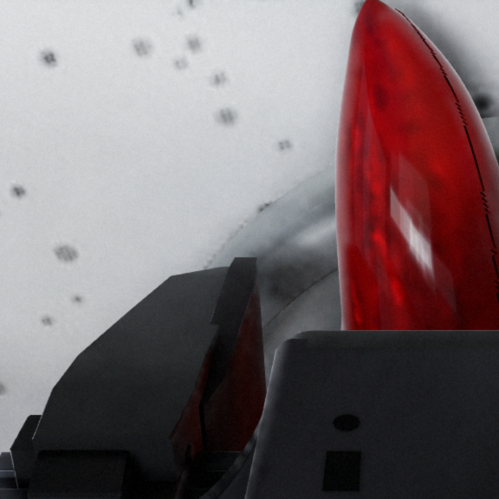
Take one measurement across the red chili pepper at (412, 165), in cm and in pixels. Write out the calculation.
Physical size ≈ 1.8 cm
Opposite edges: (335, 169), (475, 162)
Size in pixels = √((475 - 335)² + (169 - 162)²) = 140 px
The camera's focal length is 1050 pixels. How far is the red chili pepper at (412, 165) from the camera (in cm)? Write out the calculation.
Distance = focal length · physical size / size in pixels = 1050 · 1.8 / 140 = 13.5 cm
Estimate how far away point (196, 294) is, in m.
0.14
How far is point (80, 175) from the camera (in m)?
0.17
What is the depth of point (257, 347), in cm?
14.2
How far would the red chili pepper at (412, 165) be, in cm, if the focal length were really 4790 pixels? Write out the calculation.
Distance = focal length · physical size / size in pixels = 4790 · 1.8 / 140 = 61.6 cm
